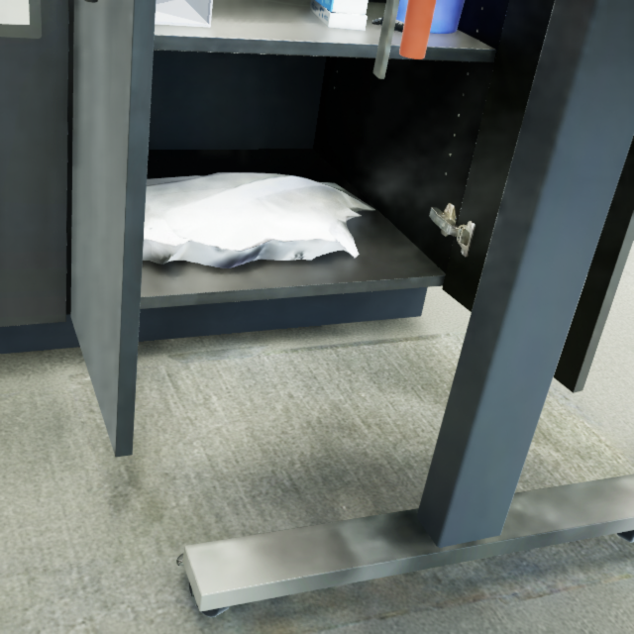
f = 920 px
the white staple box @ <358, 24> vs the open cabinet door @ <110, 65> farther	white staple box
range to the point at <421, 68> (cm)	151.5
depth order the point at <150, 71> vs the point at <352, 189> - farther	point at <352, 189>
